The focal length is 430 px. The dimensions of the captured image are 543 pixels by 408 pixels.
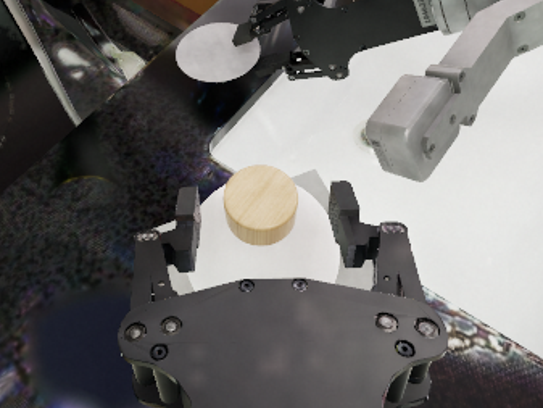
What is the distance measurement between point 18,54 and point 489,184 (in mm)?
609

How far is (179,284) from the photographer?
25.7cm

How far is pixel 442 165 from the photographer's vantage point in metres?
0.547

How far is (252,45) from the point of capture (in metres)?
0.373

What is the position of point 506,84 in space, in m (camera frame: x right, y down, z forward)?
(0.287, -0.153, 0.572)

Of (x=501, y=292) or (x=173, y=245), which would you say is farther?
(x=501, y=292)

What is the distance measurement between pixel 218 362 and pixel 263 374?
12 millimetres

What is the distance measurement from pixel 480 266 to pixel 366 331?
1.289 ft

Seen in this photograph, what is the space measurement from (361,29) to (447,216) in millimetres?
272

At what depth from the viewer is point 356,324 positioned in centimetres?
12.7

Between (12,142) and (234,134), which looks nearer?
(234,134)

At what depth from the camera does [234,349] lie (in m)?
0.120

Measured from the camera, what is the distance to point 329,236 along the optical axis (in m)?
0.206

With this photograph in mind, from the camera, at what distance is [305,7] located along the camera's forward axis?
0.304 metres

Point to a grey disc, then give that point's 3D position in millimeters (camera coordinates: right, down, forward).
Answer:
(207, 65), at (-58, -122, 361)

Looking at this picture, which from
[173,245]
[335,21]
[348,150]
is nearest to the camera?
[173,245]

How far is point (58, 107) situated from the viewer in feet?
2.075

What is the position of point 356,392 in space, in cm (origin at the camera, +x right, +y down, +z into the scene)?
(1.9, 4.5, 11.3)
